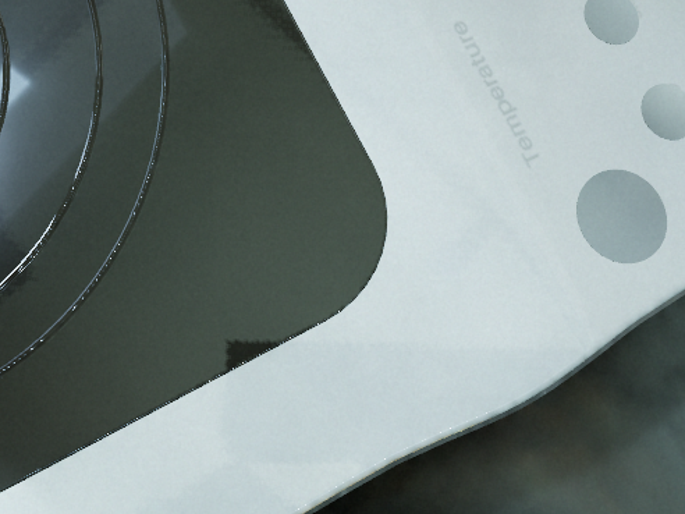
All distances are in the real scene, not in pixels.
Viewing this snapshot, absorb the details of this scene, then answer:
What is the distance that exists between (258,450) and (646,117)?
0.066 meters

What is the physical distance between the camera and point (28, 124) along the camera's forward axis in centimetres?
13.4

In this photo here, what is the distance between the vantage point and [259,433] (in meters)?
0.127

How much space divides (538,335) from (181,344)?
0.143 ft

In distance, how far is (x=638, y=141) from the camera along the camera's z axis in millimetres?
135

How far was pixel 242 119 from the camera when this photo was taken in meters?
0.132

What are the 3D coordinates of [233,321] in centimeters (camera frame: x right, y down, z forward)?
(-1.3, 0.8, 12.9)

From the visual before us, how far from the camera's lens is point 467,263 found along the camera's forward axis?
12.8 centimetres

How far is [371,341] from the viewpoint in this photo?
0.420 ft

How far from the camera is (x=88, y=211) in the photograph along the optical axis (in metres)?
0.132

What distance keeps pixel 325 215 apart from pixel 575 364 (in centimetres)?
3.6

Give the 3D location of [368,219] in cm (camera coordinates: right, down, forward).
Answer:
(0.3, -0.5, 13.0)

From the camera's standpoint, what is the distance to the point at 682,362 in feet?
0.520

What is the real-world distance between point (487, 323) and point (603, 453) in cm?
4.3

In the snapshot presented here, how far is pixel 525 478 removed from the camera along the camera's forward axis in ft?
0.517

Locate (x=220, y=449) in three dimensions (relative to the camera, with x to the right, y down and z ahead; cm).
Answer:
(-1.5, 2.3, 12.7)
